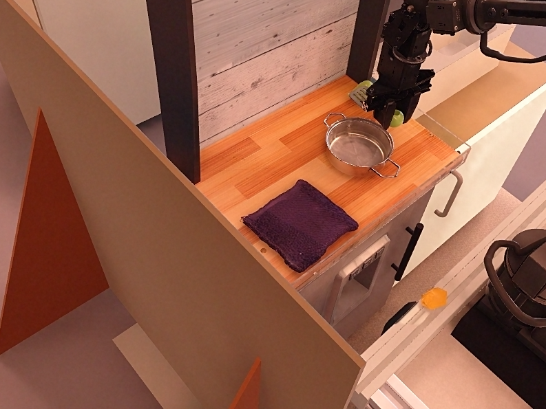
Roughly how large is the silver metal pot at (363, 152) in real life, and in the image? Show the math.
Physical size ≈ 9.7 cm
Edges: (326, 143), (393, 146)
Size in pixels = √((393 − 326)² + (146 − 143)²) = 67 px
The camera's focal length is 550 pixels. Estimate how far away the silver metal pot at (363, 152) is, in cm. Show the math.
Depth = focal length × physical size ÷ size in pixels = 550 × 9.7 ÷ 67 = 79.6 cm
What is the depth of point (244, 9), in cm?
65.1
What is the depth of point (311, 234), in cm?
68.2
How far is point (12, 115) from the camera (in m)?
1.441
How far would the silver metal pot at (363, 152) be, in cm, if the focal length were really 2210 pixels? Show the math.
Depth = focal length × physical size ÷ size in pixels = 2210 × 9.7 ÷ 67 = 320.0 cm
